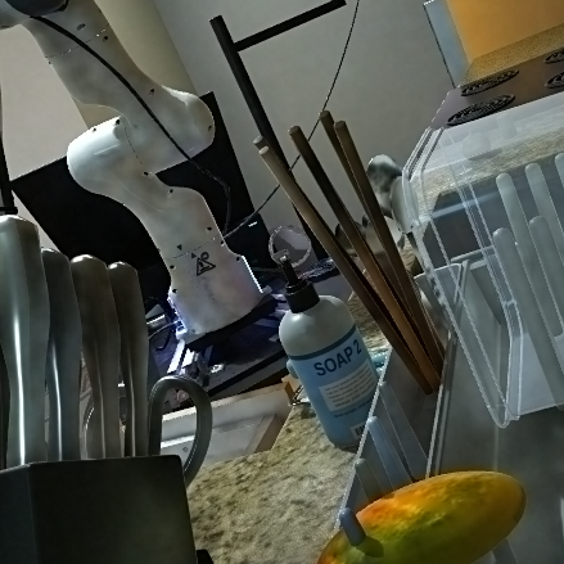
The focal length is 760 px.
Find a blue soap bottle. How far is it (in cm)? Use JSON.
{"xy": [341, 360], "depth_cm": 65.0}
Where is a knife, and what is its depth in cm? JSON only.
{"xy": [25, 334], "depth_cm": 35.4}
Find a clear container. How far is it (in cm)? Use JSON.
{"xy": [526, 211], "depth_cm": 49.0}
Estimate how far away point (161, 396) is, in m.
0.470
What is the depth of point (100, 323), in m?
0.407
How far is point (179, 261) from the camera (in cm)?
129.0
